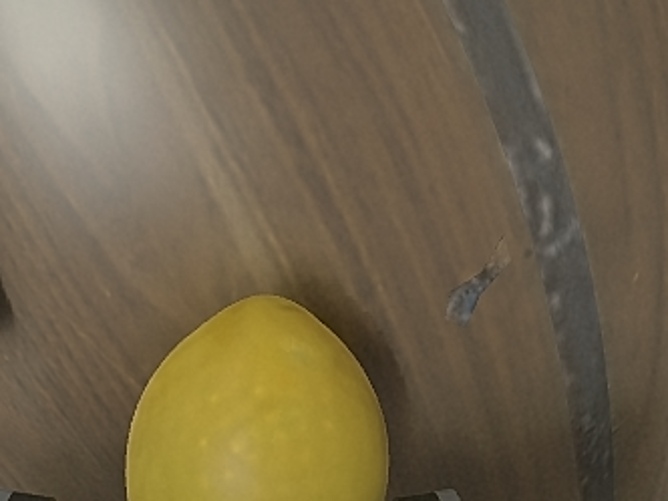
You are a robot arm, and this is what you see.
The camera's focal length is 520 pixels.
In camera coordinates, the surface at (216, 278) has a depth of 13 centimetres.
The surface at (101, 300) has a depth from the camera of 12 centimetres.
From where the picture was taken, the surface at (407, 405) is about 15 centimetres away.
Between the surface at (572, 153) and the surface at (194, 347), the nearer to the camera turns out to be the surface at (194, 347).
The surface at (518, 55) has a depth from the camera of 13 centimetres.
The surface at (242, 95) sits 12 centimetres from the camera.
